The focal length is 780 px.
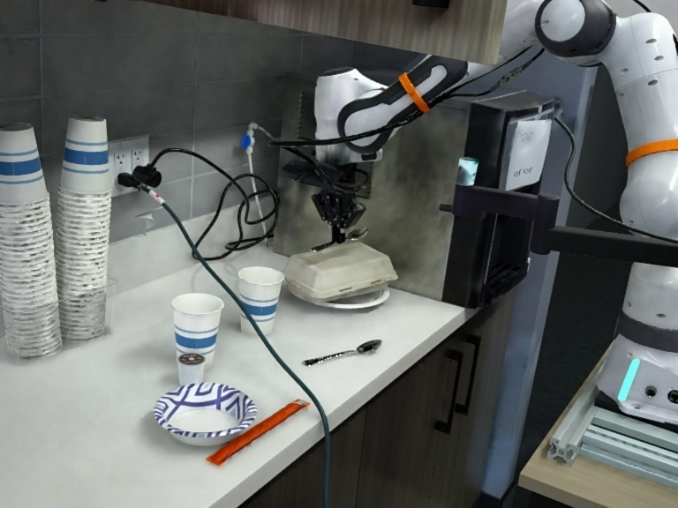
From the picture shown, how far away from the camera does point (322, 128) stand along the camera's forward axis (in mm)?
1507

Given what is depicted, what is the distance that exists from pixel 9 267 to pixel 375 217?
81.1 centimetres

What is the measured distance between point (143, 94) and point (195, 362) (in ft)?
1.97

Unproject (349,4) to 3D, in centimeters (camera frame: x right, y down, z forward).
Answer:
(1.0, -23.8, 74.6)

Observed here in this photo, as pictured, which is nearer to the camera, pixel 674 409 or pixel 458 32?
pixel 458 32

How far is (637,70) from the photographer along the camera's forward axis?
118.6 cm

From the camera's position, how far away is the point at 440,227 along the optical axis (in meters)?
1.71

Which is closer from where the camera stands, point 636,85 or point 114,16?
point 636,85

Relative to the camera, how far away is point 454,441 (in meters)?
1.99

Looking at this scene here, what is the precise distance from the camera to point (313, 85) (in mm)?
1786

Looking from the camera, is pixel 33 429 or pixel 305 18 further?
pixel 33 429

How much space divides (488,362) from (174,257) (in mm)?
881

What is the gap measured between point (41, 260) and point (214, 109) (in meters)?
0.64

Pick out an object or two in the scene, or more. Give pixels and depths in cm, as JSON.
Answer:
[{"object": "patterned paper cup", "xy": [192, 309], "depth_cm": 137.6}, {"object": "beige food pack", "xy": [376, 269], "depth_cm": 167.4}]

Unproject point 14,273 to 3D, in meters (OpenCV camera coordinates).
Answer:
(-0.526, 0.032, 1.270)

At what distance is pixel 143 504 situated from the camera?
3.294ft

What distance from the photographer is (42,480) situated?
1.03 metres

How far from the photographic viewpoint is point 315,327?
1561 mm
